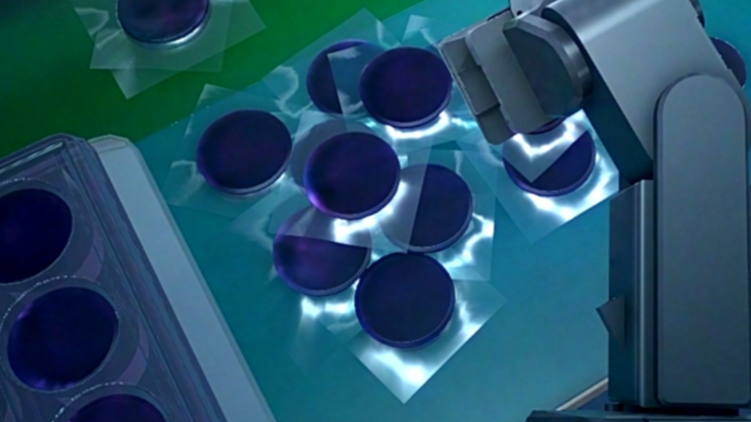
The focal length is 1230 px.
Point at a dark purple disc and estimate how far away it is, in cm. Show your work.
Location: (324, 184)
Endpoints: (285, 168), (419, 199)
Apparent size = √((419 − 285)² + (199 − 168)²) = 138 px
Actual size ≈ 9.0 cm
Depth = focal length × actual size ÷ apparent size = 1230 × 9.0 ÷ 138 = 80.2 cm
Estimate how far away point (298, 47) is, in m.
0.86
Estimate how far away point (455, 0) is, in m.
0.89
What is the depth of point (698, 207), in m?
0.55
